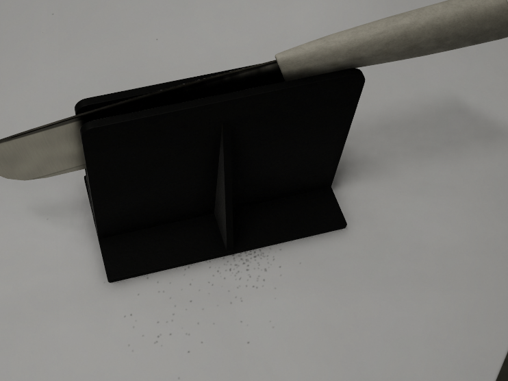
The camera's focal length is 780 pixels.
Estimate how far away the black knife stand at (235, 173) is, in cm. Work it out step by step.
True size ≈ 15.9 cm
Edges: (89, 204), (342, 152)
Size in pixels = √((342 − 89)² + (204 − 152)²) = 258 px
Depth = focal length × true size / size in pixels = 780 × 15.9 / 258 = 48.1 cm
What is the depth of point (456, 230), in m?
0.510
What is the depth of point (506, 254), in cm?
50.0
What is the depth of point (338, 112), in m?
0.449
